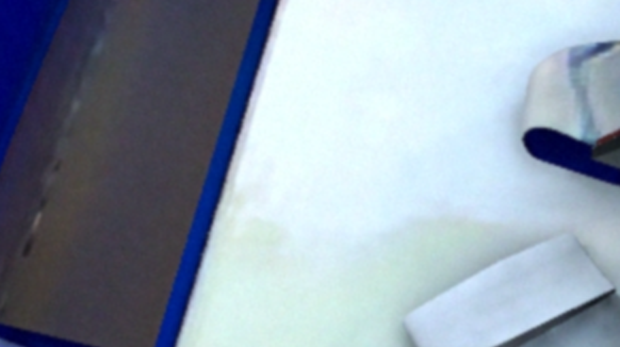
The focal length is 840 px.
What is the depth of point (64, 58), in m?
0.955
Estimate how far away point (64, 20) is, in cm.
97.8
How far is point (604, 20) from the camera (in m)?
0.405
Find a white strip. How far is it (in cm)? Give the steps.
Pixel: (555, 294)
Opposite edges: (487, 268), (528, 341)
Size in pixels = sqrt((528 - 487)**2 + (341 - 268)**2) = 84 px
Actual size ~ 3.6 cm
Depth = focal length * actual size / size in pixels = 840 * 3.6 / 84 = 36.0 cm
